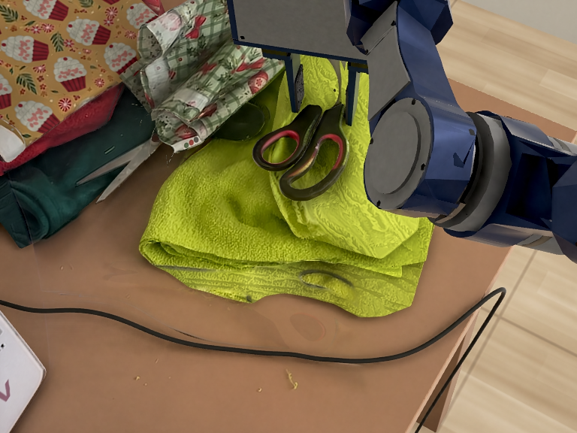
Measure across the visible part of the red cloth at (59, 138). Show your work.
True span ≈ 12.8 cm
Edges: (14, 168), (119, 99)
Apparent span = √((119 − 14)² + (168 − 99)²) = 126 px
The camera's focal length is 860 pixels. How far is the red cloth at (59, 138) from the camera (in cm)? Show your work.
Distance = focal length × true span ÷ apparent span = 860 × 12.8 ÷ 126 = 87.4 cm
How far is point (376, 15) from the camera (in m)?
0.490
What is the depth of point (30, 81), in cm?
86.2
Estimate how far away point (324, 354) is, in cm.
76.8
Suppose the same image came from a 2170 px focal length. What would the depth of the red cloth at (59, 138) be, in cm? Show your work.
Distance = focal length × true span ÷ apparent span = 2170 × 12.8 ÷ 126 = 220.4 cm
